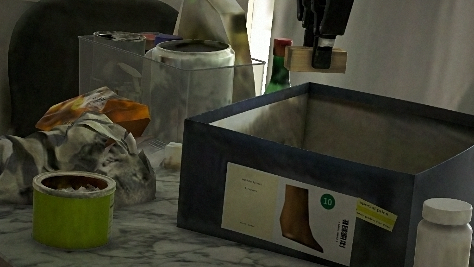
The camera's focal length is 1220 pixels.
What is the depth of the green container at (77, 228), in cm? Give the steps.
Actual span: about 8.1 cm
Edges: (32, 209), (112, 212)
Apparent span = sqrt((112 - 32)^2 + (212 - 209)^2) = 80 px
Distance = focal length * actual span / apparent span = 1220 * 8.1 / 80 = 123.5 cm
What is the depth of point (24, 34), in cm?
278.3
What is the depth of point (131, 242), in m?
1.284
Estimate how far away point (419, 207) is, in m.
1.223
